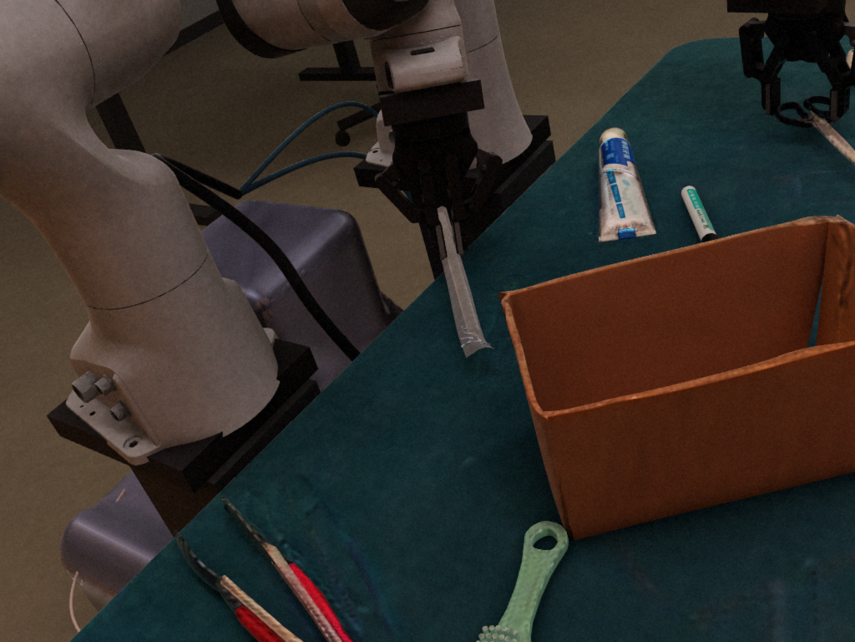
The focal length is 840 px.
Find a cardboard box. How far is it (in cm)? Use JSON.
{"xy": [731, 363], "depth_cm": 66.7}
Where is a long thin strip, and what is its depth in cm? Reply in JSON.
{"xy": [456, 272], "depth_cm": 82.6}
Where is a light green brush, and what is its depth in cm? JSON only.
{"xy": [528, 595], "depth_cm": 54.4}
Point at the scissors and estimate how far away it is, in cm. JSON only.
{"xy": [826, 126], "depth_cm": 90.2}
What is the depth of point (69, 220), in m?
0.614
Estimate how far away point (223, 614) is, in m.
0.601
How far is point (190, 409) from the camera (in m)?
0.716
